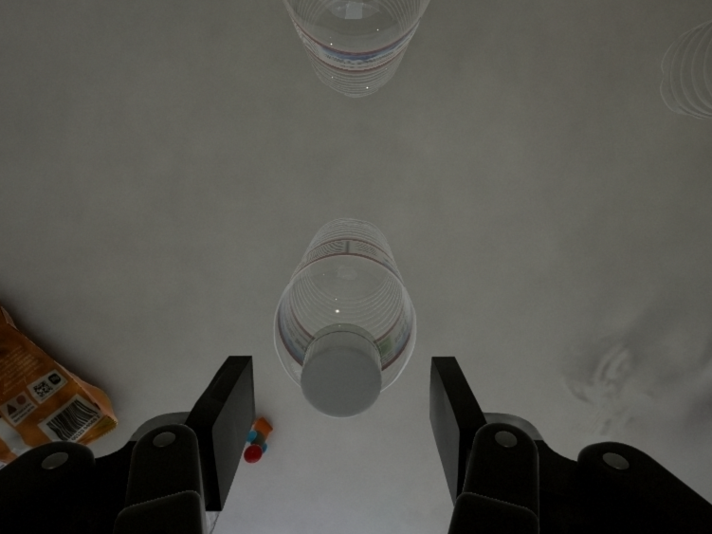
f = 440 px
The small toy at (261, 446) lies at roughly 34.6 centimetres from the camera.
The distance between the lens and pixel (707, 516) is 6.9 centimetres.
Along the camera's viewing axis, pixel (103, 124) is 31.4 centimetres out.
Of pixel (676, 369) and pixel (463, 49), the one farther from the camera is pixel (676, 369).
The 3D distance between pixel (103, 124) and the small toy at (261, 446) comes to 26.8 centimetres.
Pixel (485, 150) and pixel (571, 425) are 24.3 centimetres apart.
